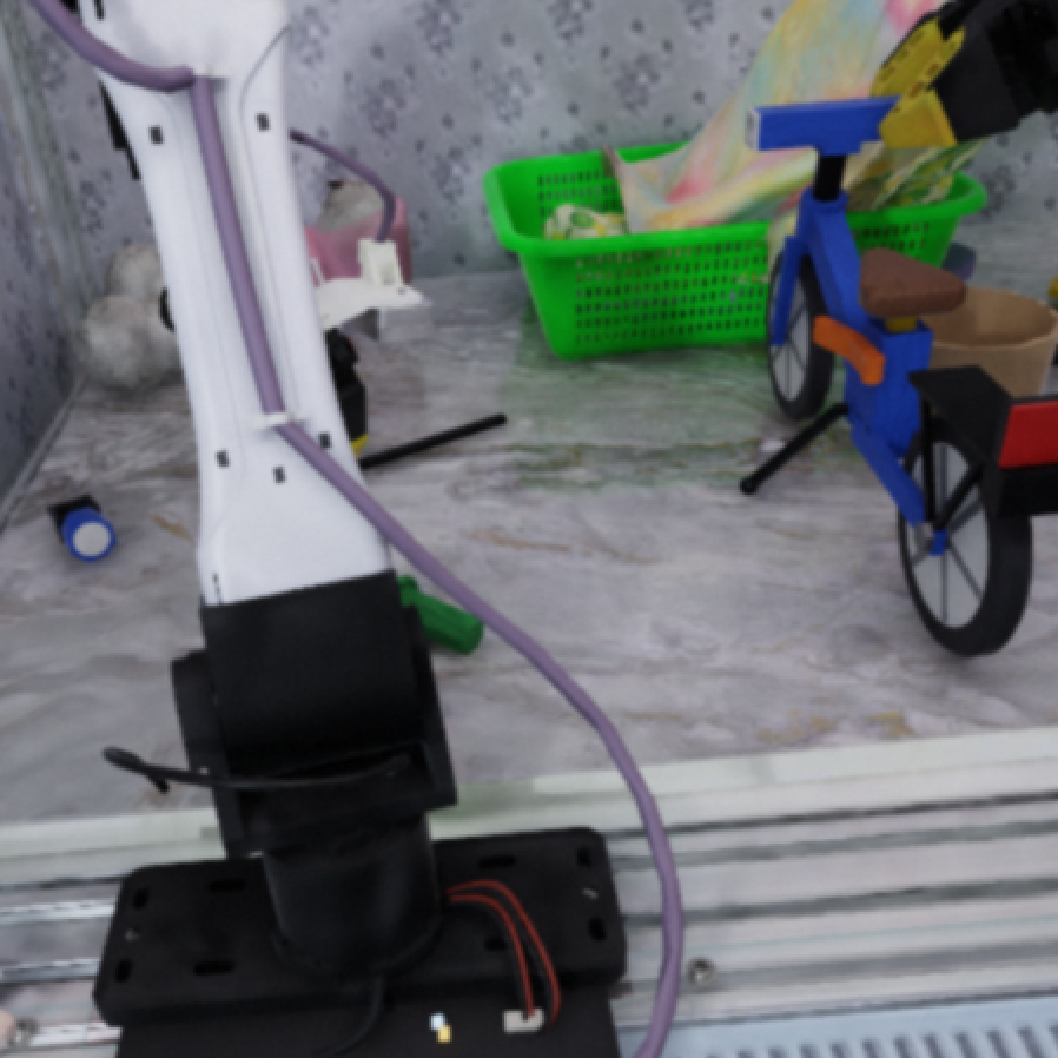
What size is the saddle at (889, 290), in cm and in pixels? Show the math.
Physical span: about 4.9 cm
Edges: (857, 278), (949, 312)
Apparent span = sqrt((949 - 857)^2 + (312 - 278)^2) = 98 px
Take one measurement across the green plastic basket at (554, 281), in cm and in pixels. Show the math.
Physical span: about 18.3 cm
Edges: (520, 262), (765, 237)
Apparent span = sqrt((765 - 520)^2 + (262 - 237)^2) = 246 px
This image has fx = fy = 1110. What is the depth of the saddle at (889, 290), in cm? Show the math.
Distance from the camera = focal length * physical span / apparent span = 1110 * 4.9 / 98 = 55.5 cm
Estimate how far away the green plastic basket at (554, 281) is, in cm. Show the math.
Distance from the camera = focal length * physical span / apparent span = 1110 * 18.3 / 246 = 82.6 cm
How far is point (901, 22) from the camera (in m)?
0.77
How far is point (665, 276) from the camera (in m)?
0.85
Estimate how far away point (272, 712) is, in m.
0.36
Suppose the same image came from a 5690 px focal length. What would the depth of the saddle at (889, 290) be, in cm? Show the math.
Distance from the camera = focal length * physical span / apparent span = 5690 * 4.9 / 98 = 284.5 cm
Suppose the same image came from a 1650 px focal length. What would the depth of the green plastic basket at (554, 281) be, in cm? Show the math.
Distance from the camera = focal length * physical span / apparent span = 1650 * 18.3 / 246 = 122.7 cm
